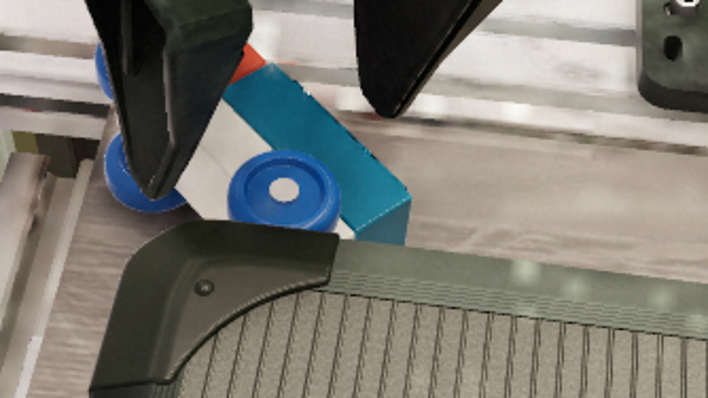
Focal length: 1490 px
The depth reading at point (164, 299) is 32.8 cm.
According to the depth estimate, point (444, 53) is 42.0 cm from the camera.
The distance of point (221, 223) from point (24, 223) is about 16.9 cm.
